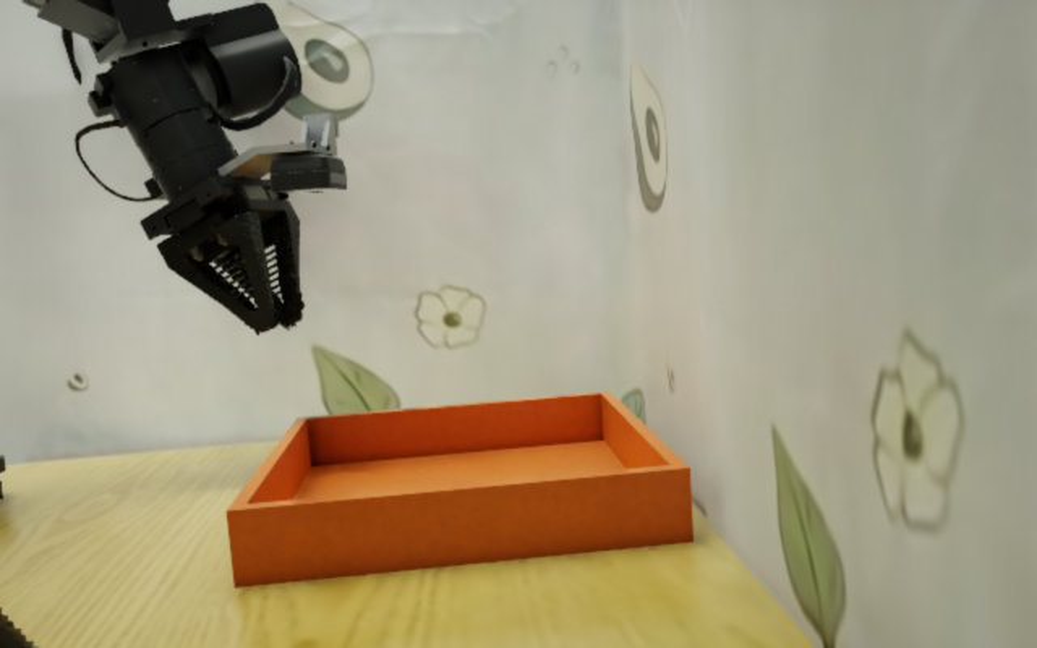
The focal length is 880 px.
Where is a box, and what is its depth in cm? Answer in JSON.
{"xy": [629, 478], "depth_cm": 44.2}
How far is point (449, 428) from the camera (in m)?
0.639
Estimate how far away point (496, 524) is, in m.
0.438
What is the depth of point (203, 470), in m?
0.661
